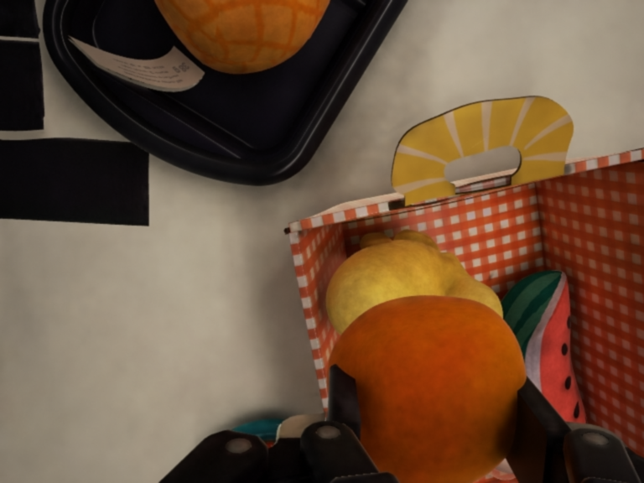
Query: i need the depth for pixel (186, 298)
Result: 365 millimetres
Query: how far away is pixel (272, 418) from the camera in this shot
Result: 393 millimetres
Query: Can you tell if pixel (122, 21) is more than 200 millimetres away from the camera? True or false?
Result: true
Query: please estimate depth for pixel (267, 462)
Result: 115 millimetres
